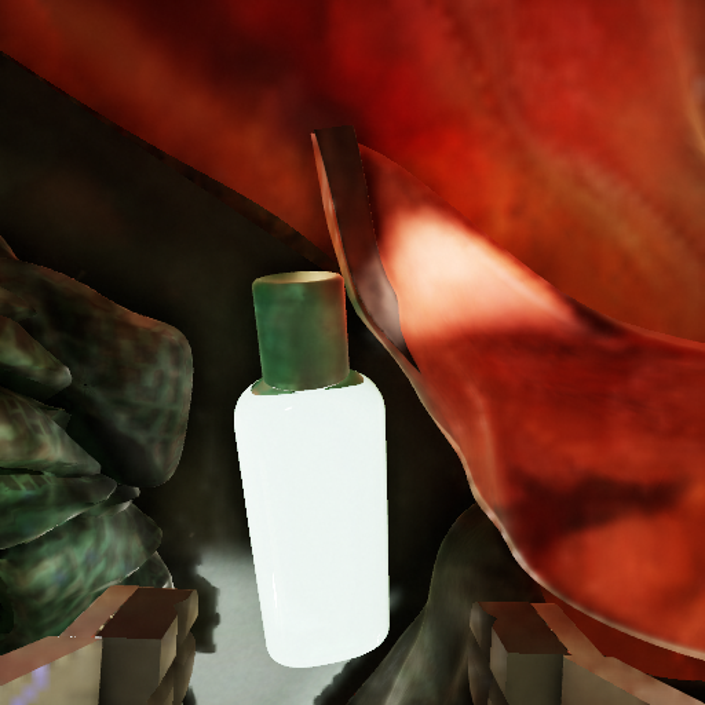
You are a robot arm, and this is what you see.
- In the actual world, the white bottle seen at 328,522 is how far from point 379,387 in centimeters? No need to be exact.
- 4 centimetres
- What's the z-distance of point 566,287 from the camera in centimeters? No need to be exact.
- 14 centimetres
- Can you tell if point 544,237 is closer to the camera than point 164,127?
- no
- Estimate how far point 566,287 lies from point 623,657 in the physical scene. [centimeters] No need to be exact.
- 11 centimetres
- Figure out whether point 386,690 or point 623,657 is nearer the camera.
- point 623,657
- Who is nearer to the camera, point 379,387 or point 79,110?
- point 79,110
